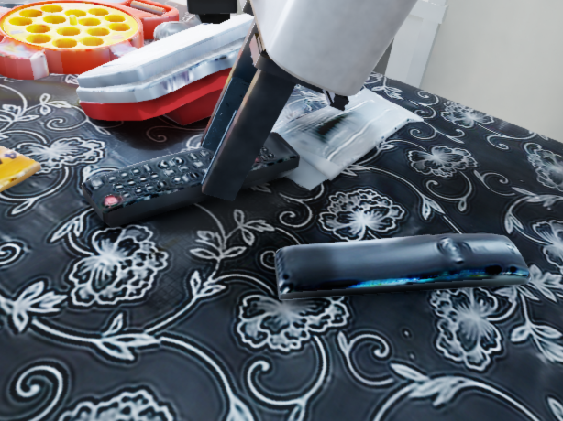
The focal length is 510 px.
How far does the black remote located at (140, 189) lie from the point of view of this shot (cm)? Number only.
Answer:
35.4
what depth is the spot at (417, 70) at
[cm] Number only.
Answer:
196.6
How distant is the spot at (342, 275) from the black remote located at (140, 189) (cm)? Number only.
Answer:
15.0
